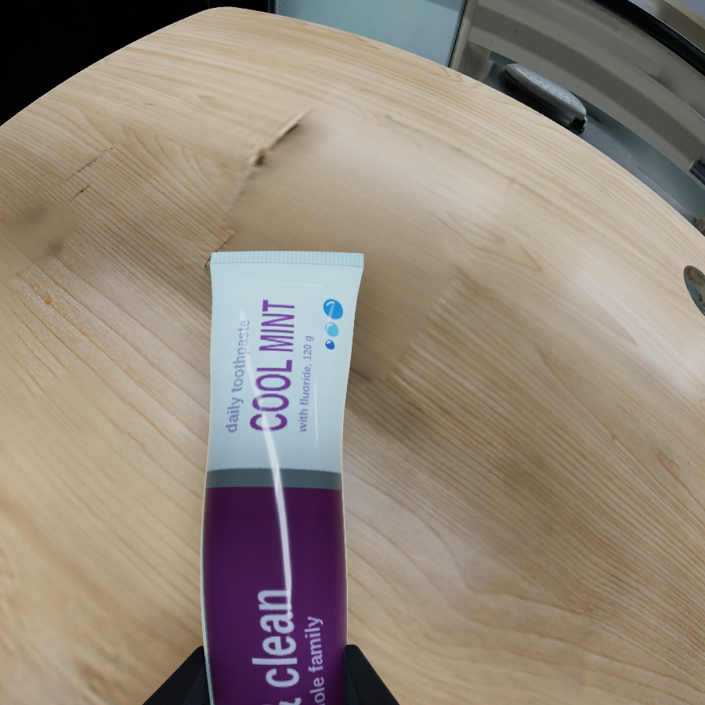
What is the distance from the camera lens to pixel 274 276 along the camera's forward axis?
11.2 centimetres

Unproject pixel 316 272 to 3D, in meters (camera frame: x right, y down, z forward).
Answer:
(-0.010, -0.023, 0.117)

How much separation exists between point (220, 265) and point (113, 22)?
1781mm

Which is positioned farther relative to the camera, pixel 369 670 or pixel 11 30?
pixel 11 30

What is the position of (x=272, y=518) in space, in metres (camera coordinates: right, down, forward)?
(-0.017, 0.035, 0.082)

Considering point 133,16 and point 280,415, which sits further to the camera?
point 133,16

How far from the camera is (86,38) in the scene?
989mm

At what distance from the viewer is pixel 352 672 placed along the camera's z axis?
0.07 meters

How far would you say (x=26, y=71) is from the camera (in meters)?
0.84

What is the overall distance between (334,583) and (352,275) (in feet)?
0.27

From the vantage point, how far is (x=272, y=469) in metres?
0.09

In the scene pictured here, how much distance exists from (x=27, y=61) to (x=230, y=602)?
1.61 m

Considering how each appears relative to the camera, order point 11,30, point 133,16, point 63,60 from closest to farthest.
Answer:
1. point 11,30
2. point 63,60
3. point 133,16

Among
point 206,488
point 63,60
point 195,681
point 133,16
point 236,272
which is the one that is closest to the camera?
point 195,681

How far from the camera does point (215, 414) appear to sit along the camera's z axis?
0.10m

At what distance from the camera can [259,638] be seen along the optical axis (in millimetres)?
70

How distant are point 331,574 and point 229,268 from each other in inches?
3.39

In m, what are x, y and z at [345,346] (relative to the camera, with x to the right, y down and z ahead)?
(-0.002, -0.002, 0.112)

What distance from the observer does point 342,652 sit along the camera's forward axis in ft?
0.25

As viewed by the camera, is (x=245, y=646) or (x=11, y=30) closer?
(x=245, y=646)

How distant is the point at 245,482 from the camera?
0.09 metres

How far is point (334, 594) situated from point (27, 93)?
1.64 meters
